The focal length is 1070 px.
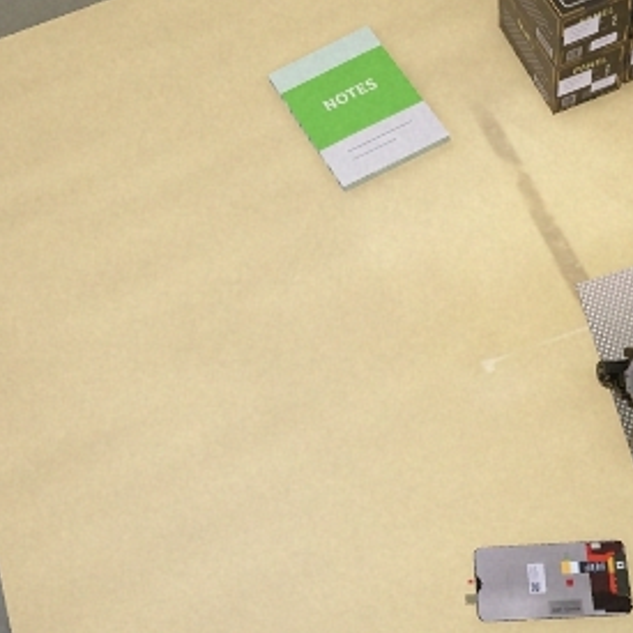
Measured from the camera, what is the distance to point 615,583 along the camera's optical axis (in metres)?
1.048

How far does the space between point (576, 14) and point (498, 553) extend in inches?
23.30

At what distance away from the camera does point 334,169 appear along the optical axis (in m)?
1.310

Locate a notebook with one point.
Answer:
[357,72]

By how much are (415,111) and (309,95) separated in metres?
0.142

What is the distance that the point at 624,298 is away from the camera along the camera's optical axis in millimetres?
1182

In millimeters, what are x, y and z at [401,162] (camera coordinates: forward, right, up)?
(1309, 105, 191)

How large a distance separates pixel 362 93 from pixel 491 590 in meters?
0.640

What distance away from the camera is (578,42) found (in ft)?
3.949

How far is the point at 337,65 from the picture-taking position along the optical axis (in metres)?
1.384

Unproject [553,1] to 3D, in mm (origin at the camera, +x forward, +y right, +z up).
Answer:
(1172, 269, 358)

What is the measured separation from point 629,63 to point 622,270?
0.913 ft

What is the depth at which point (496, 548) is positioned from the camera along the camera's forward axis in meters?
1.083

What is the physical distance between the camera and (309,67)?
139.0 cm

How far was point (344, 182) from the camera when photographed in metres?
1.299
